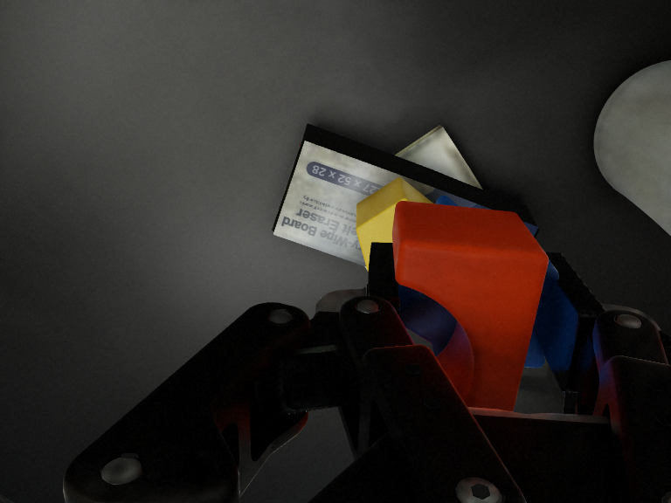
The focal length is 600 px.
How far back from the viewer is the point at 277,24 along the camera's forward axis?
1.004ft

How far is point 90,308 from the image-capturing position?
36.7cm

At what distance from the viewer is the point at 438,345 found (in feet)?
0.516

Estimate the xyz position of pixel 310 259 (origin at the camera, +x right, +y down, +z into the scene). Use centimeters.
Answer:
(-1.5, 0.5, 35.0)

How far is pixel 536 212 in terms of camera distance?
0.335m

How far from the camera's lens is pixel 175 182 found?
13.28 inches

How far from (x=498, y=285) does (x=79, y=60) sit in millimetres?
281

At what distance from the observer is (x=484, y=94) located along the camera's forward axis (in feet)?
1.031

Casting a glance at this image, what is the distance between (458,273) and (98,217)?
0.921ft

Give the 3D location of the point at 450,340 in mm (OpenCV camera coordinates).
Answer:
(30, 23, 155)

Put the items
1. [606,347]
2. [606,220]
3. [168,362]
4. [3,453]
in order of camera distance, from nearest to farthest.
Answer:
1. [606,347]
2. [606,220]
3. [168,362]
4. [3,453]

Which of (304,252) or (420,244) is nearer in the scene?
(420,244)

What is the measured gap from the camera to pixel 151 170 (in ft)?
1.100

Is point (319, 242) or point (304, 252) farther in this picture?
point (304, 252)

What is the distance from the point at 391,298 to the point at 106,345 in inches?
11.43

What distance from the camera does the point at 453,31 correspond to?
0.997 ft

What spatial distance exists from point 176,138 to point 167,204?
39mm
